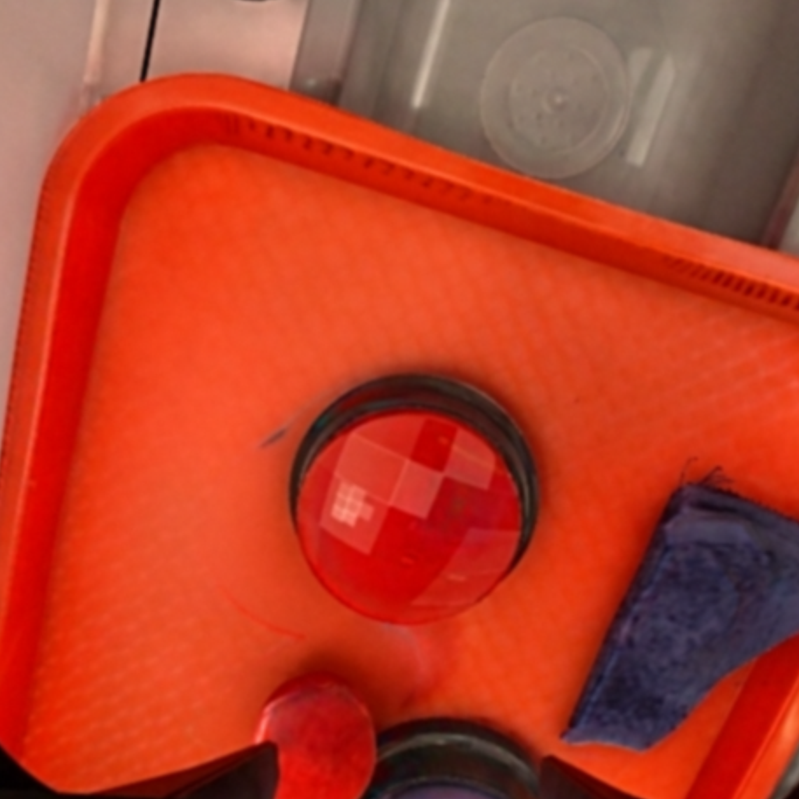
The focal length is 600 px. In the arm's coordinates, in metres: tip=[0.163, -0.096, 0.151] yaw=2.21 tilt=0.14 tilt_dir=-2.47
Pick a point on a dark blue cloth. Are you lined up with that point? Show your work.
Dark blue cloth: at (724, 569)
Spot straight below the gripper: (418, 585)
Offset right in the image ~ 0.101 m
Offset up in the image ~ 0.018 m
Image right, in the arm's axes = (cos(yaw), sin(yaw)) = (cos(2.21), sin(2.21)) = (-0.597, 0.803)
Image up, in the arm's axes = (-sin(yaw), cos(yaw)) = (-0.803, -0.597)
Move = offset right * image right + offset up * image up = 0.101 * (-0.597, 0.803) + 0.018 * (-0.803, -0.597) = (-0.075, 0.070) m
Target = tip + move = (0.163, -0.096) + (-0.075, 0.070) = (0.088, -0.026) m
Distance to move = sqrt((-0.075)**2 + 0.070**2) = 0.103 m
Lined up (within 0.02 m)? 0.103 >= 0.02, so no
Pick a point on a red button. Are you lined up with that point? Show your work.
Red button: at (396, 464)
Spot straight below the gripper: (418, 585)
Offset right in the image ~ -0.008 m
Offset up in the image ~ 0.057 m
Image right, in the arm's axes = (cos(yaw), sin(yaw)) = (cos(2.21), sin(2.21)) = (-0.597, 0.803)
Image up, in the arm's axes = (-sin(yaw), cos(yaw)) = (-0.803, -0.597)
Move = offset right * image right + offset up * image up = -0.008 * (-0.597, 0.803) + 0.057 * (-0.803, -0.597) = (-0.041, -0.040) m
Target = tip + move = (0.163, -0.096) + (-0.041, -0.040) = (0.122, -0.136) m
Distance to move = sqrt((-0.041)**2 + (-0.040)**2) = 0.057 m
Lined up (within 0.02 m)? 0.057 >= 0.02, so no
